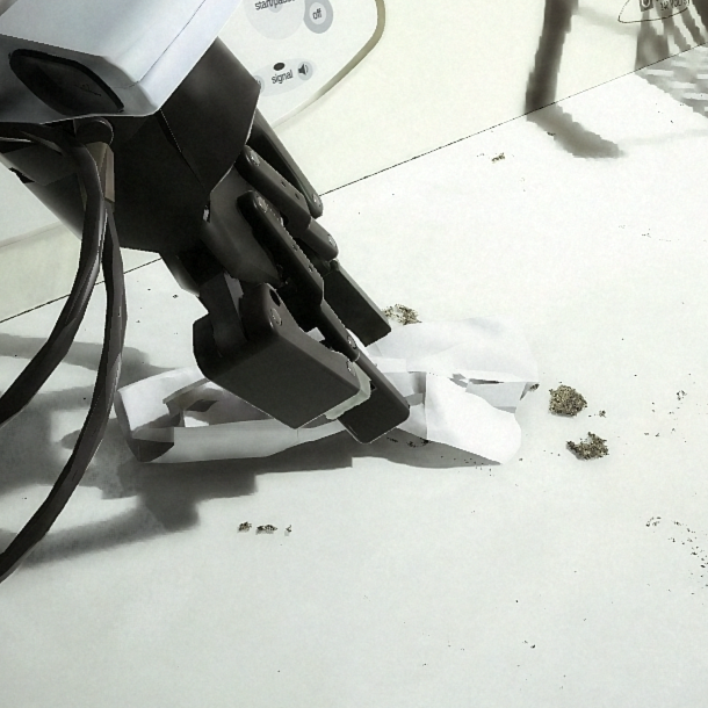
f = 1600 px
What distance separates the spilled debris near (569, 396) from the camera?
24.0 inches
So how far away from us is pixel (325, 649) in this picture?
19.4 inches
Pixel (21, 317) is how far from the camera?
25.4 inches
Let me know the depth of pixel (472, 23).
31.4 inches
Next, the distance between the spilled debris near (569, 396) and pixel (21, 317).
8.7 inches
